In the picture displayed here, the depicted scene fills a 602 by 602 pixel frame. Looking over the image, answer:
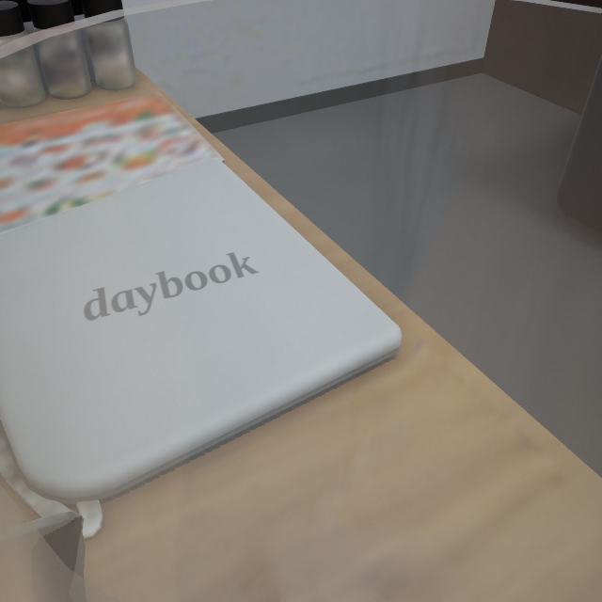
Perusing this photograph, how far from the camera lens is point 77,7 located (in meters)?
0.551

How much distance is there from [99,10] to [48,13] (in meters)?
0.044

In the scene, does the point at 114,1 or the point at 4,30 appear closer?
the point at 4,30

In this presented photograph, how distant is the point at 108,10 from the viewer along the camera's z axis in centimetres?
53.3

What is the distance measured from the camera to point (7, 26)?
49.9cm

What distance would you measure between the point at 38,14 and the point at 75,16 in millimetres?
50

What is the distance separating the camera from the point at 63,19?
0.518 metres

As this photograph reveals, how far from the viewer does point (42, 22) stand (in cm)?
51.4

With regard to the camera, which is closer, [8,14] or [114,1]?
[8,14]

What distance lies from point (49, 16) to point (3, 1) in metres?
0.043

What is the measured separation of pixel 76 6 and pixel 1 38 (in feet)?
0.275

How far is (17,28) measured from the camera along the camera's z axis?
506 mm

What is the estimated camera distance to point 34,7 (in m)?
0.508

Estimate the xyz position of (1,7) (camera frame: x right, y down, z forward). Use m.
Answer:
(-0.254, -0.249, 0.497)

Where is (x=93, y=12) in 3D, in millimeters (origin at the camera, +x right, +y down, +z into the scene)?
(-188, -261, 532)

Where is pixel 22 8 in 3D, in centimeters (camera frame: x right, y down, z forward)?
(-25.1, -26.3, 52.8)

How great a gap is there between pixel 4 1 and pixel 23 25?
2.5 cm

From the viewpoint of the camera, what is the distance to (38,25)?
518mm

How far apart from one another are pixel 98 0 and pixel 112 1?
1.2 centimetres

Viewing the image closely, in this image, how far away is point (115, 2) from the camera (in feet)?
1.750
